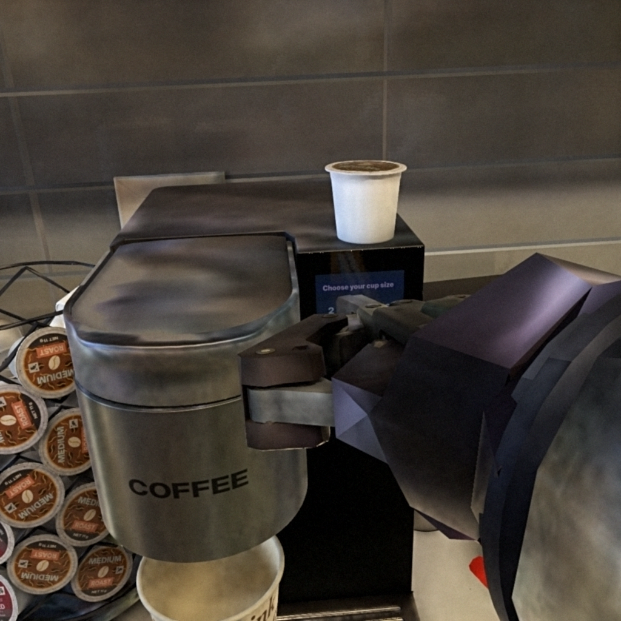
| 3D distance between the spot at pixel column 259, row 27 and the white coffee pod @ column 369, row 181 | 370 mm |
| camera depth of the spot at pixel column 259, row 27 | 652 mm |
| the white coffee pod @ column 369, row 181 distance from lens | 370 mm |
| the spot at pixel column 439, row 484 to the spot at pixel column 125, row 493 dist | 224 mm |
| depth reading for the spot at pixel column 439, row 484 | 122 mm |
